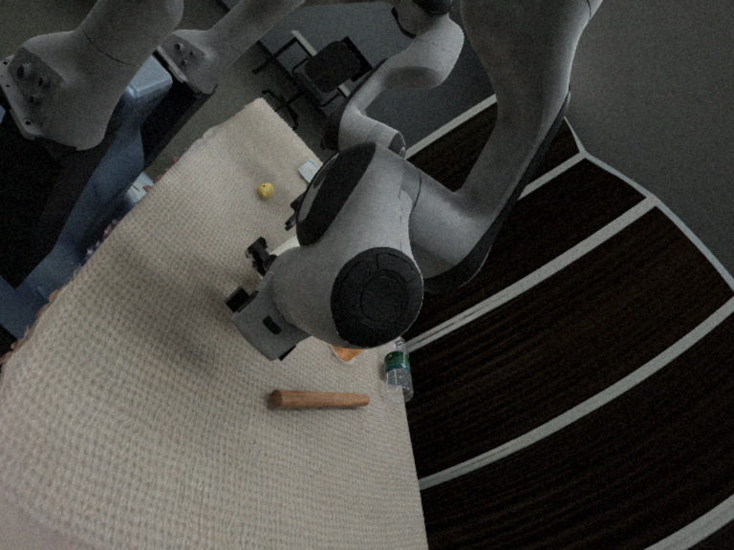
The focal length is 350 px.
Can you tell how far the clear plastic bottle at pixel (399, 382) is from the camera (cm)?
Maybe 73.5 cm.

The surface at (448, 317) and the brown wooden stick at pixel (279, 399): which one is nearer to the camera?
That would be the brown wooden stick at pixel (279, 399).

Now determine: the surface at (230, 154) or the surface at (680, 454), which is farther from the camera?
The surface at (230, 154) sits farther back.

What depth would a depth sensor at the camera report for the surface at (52, 376) (cm)?
I'd estimate 22.0 cm.

does the surface at (198, 85) sit closer to the lens than the surface at (163, 216) does
Nope.

Can you measure the clear plastic bottle at pixel (399, 382) to the surface at (448, 317) (cm)?
59.1 cm or so.

From the viewpoint of this shot, is the surface at (484, 541) under 46 cm away?
Nope.

